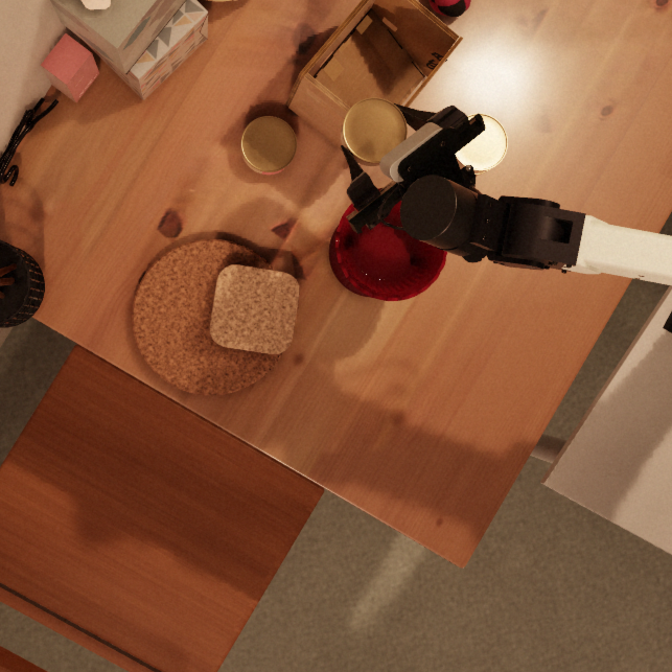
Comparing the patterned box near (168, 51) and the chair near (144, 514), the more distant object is the chair.
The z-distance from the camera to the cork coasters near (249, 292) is 1.41 m.
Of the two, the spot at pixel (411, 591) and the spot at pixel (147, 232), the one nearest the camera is the spot at pixel (147, 232).
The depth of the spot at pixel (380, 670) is 2.23 m.
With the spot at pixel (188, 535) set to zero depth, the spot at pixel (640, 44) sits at -0.23 m.
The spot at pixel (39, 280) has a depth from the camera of 1.39 m.
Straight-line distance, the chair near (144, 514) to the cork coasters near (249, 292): 0.49 m.
